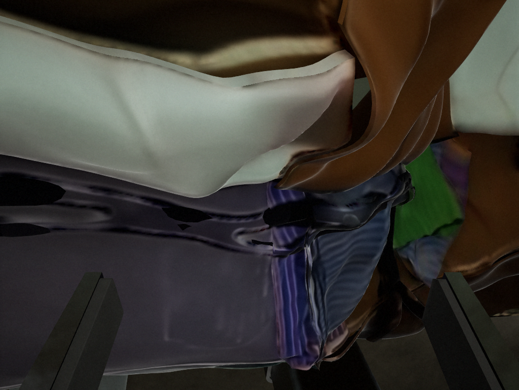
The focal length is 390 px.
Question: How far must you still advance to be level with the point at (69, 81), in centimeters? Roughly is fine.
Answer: 4 cm.

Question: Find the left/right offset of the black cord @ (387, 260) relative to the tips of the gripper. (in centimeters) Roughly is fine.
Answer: 11 cm right.

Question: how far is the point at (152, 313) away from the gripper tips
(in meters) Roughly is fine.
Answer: 0.15 m.

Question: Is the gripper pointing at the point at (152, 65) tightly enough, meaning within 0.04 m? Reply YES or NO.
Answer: NO.

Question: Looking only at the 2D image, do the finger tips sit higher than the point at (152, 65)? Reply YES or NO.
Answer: NO.

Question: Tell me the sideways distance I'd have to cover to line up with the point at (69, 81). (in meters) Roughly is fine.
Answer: 0.06 m left.

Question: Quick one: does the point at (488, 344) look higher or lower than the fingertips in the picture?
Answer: Lower.

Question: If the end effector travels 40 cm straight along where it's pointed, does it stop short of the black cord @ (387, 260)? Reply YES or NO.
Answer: NO.

